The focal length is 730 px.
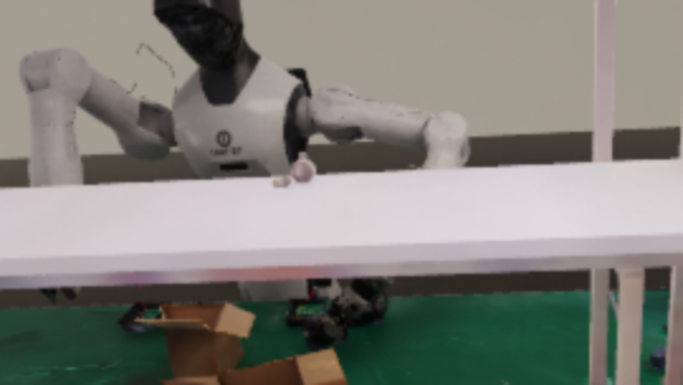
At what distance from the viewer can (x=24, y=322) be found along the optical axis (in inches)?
78.90

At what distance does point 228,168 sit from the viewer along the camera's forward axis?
5.986 ft

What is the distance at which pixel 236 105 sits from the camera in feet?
5.839

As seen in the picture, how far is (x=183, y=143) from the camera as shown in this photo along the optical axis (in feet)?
6.013

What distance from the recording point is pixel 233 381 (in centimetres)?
136.4

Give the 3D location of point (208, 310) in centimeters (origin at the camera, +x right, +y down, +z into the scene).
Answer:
(-28.4, 26.6, 166.1)

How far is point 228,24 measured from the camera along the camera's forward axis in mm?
1706

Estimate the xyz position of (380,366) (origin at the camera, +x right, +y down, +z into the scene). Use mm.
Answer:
(88, 377, 1554)

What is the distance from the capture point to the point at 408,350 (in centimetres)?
159.7

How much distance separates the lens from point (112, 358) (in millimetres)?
1758

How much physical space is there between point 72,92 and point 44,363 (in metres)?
0.622
